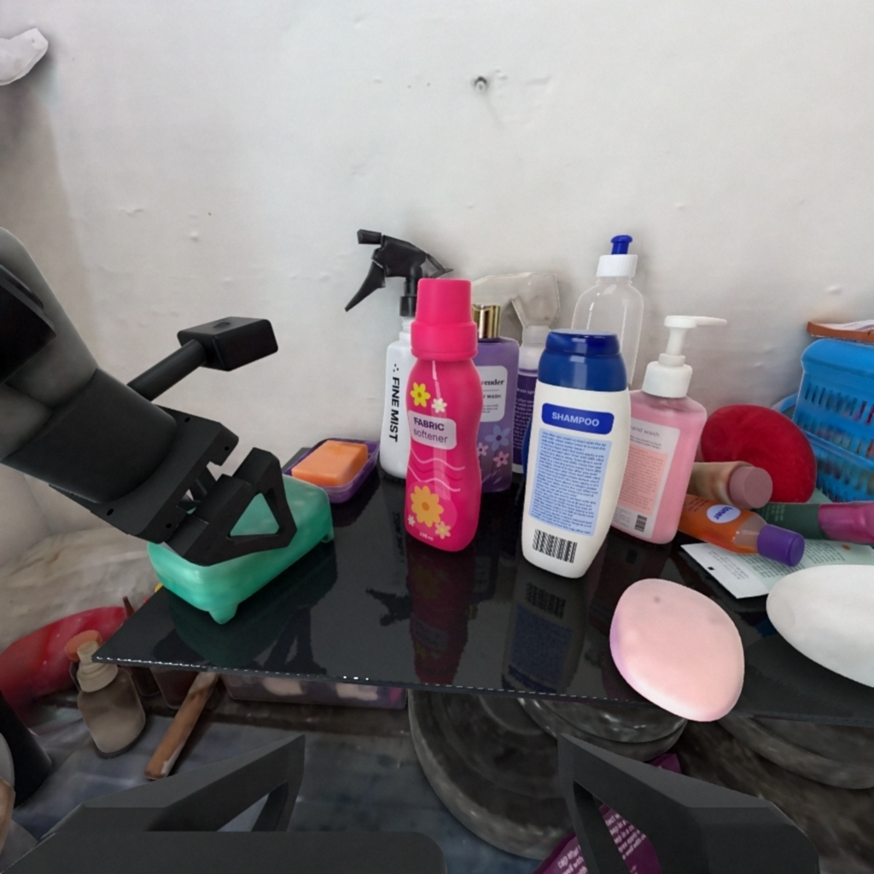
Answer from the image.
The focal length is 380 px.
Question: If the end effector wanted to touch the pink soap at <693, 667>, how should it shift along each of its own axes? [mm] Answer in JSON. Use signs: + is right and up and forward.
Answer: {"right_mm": 134, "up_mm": 3, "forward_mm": 60}

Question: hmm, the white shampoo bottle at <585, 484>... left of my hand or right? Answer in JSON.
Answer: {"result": "right"}

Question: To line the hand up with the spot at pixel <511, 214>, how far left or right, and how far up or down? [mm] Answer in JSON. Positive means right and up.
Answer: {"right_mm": 77, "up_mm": 366}

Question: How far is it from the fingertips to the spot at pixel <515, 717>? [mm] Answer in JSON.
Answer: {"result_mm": 342}

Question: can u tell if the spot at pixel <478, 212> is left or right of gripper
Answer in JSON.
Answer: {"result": "right"}

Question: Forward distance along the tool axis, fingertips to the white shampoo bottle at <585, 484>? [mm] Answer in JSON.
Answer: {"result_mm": 103}

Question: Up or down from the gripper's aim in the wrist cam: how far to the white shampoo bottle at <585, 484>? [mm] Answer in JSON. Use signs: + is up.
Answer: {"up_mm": 97}

